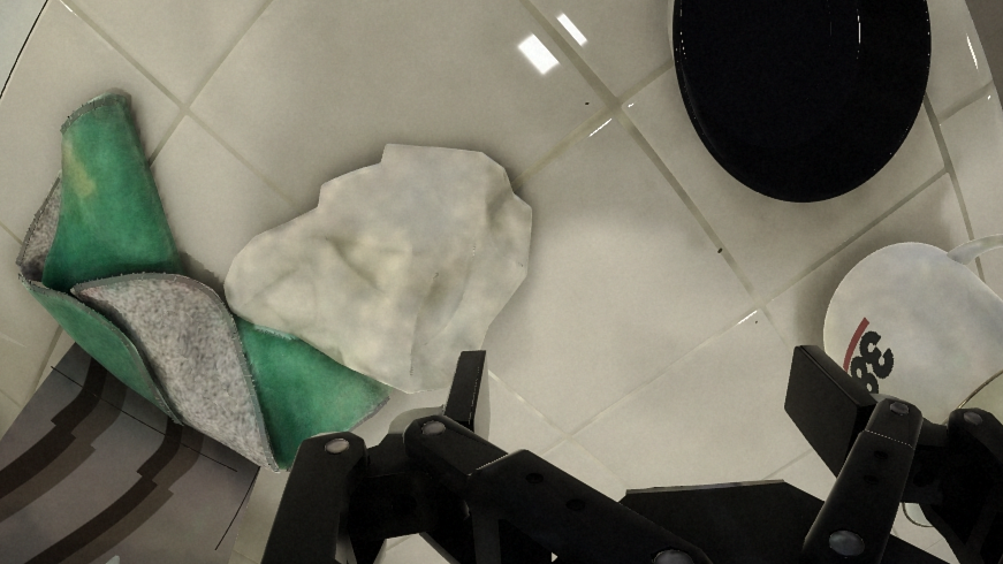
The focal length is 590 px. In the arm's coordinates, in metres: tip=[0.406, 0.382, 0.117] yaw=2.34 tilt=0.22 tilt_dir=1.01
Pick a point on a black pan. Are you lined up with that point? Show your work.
Black pan: pixel (790, 59)
Going straight down, the gripper lands at: (599, 250)
Gap right in the image: about 0.059 m
Gap up in the image: about 0.082 m
Image right, in the arm's axes = (cos(yaw), sin(yaw)) = (cos(2.34), sin(2.34)) = (-0.696, 0.718)
Image up, in the arm's axes = (-sin(yaw), cos(yaw)) = (-0.718, -0.696)
Move = gap right * image right + gap up * image up = 0.059 * (-0.696, 0.718) + 0.082 * (-0.718, -0.696) = (-0.100, -0.015) m
Target = tip + move = (0.406, 0.382) + (-0.100, -0.015) = (0.306, 0.367) m
Length of the move = sqrt((-0.100)^2 + (-0.015)^2) = 0.101 m
Lined up (within 0.02 m)? 0.101 >= 0.02, so no
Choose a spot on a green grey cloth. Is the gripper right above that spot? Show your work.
Green grey cloth: pixel (98, 286)
Going straight down, the gripper lands at: (599, 250)
Gap right in the image: about -0.198 m
Gap up in the image: about 0.014 m, ignoring height (the point only appears below the landing spot because of the viewpoint)
Image right, in the arm's axes = (cos(yaw), sin(yaw)) = (cos(2.34), sin(2.34)) = (-0.696, 0.718)
Image up, in the arm's axes = (-sin(yaw), cos(yaw)) = (-0.718, -0.696)
Move = gap right * image right + gap up * image up = -0.198 * (-0.696, 0.718) + 0.014 * (-0.718, -0.696) = (0.128, -0.152) m
Target = tip + move = (0.406, 0.382) + (0.128, -0.152) = (0.534, 0.230) m
Length of the move = sqrt(0.128^2 + (-0.152)^2) = 0.199 m
Lined up (within 0.02 m)? 0.199 >= 0.02, so no
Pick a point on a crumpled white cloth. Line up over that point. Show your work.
Crumpled white cloth: pixel (384, 291)
Going straight down, the gripper lands at: (599, 250)
Gap right in the image: about -0.082 m
Gap up in the image: about -0.004 m
Image right, in the arm's axes = (cos(yaw), sin(yaw)) = (cos(2.34), sin(2.34)) = (-0.696, 0.718)
Image up, in the arm's axes = (-sin(yaw), cos(yaw)) = (-0.718, -0.696)
Move = gap right * image right + gap up * image up = -0.082 * (-0.696, 0.718) + (-0.004) * (-0.718, -0.696) = (0.060, -0.056) m
Target = tip + move = (0.406, 0.382) + (0.060, -0.056) = (0.466, 0.326) m
Length of the move = sqrt(0.060^2 + (-0.056)^2) = 0.082 m
Lined up before the move (within 0.02 m)? 0.082 >= 0.02, so no
